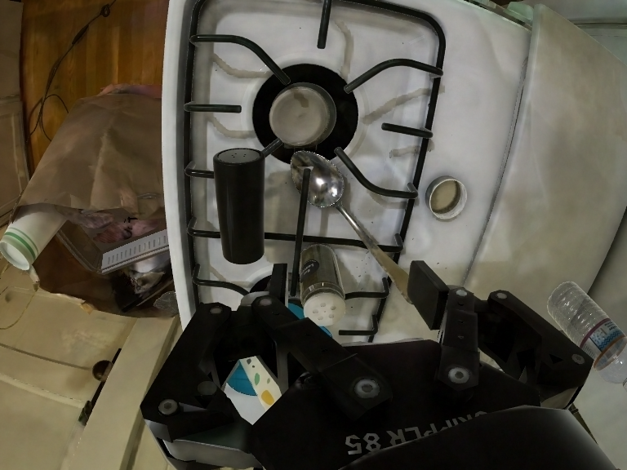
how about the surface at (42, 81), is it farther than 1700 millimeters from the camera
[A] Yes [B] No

[B] No

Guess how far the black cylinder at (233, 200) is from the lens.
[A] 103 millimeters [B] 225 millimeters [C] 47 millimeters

[B] 225 millimeters

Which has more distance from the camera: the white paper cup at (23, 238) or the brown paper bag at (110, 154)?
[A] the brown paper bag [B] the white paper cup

[A] the brown paper bag

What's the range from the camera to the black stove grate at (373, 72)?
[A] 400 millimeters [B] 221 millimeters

[B] 221 millimeters

